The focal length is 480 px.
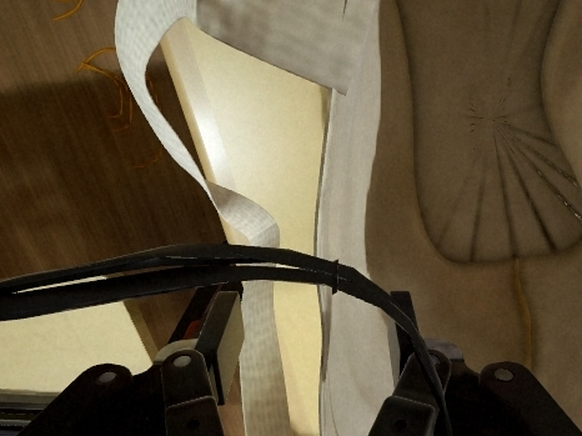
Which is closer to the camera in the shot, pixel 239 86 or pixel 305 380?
pixel 239 86

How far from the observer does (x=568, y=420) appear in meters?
0.102

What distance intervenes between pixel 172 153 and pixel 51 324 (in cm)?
29.5

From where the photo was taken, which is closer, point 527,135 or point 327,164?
point 327,164

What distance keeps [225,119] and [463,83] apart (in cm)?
21.5

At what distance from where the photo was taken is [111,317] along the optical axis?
482mm

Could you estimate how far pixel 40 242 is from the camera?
4.772 ft

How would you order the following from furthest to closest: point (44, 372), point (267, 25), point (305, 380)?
1. point (305, 380)
2. point (44, 372)
3. point (267, 25)

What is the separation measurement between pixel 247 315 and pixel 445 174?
25.5 centimetres

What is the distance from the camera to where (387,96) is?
35.9cm

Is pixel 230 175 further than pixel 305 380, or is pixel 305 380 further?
pixel 305 380

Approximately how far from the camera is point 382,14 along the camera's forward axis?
321 mm

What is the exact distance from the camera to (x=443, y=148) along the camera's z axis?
0.446m

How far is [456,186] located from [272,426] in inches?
11.88

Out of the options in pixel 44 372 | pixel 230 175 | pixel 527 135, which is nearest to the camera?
pixel 527 135

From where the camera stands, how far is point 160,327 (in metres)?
1.531

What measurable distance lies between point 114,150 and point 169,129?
112.5cm

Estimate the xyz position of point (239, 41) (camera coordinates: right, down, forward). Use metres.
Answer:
(-0.012, -0.042, 0.124)

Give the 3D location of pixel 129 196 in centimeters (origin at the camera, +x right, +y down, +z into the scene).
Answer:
(-42.9, -5.1, 136.7)

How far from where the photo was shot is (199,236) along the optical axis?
1391mm

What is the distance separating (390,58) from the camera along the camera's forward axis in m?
0.360

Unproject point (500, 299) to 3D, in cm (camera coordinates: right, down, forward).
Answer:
(19.5, 7.5, 42.9)

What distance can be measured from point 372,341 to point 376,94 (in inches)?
6.37
